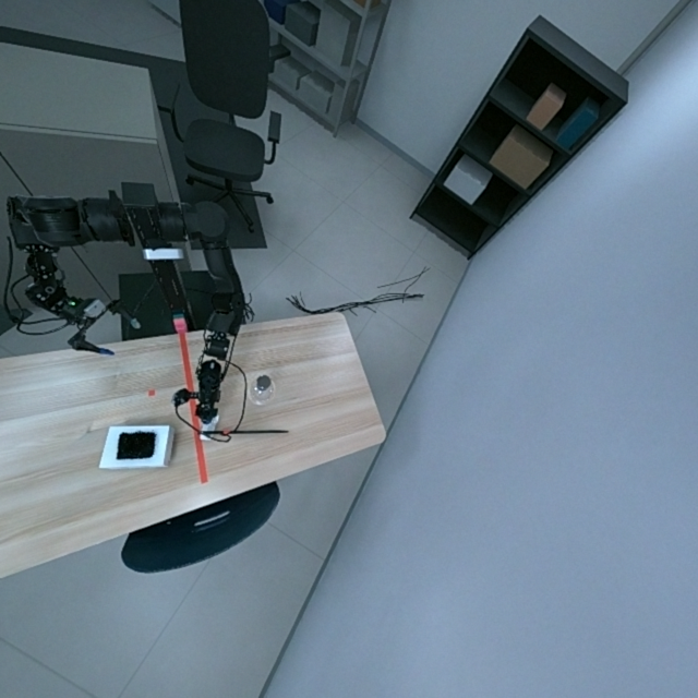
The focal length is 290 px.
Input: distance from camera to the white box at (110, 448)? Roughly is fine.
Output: I'd estimate 83 centimetres.
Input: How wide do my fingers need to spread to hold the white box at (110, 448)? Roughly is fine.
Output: My estimate is 12 centimetres.
